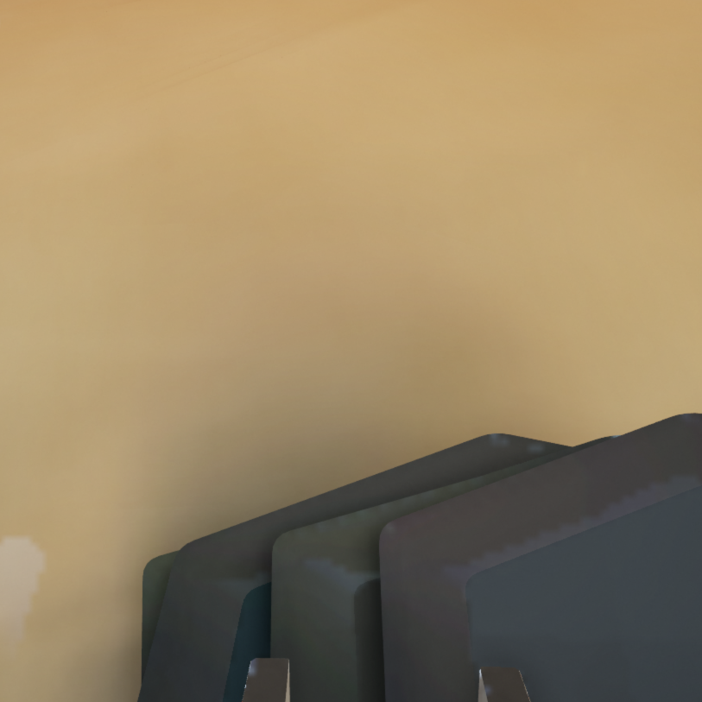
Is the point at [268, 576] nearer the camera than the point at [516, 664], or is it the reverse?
the point at [516, 664]
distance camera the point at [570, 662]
around 21.0cm
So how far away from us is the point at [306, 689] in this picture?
around 21.5cm
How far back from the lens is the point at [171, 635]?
around 23.5cm
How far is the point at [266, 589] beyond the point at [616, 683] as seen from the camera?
around 3.3cm
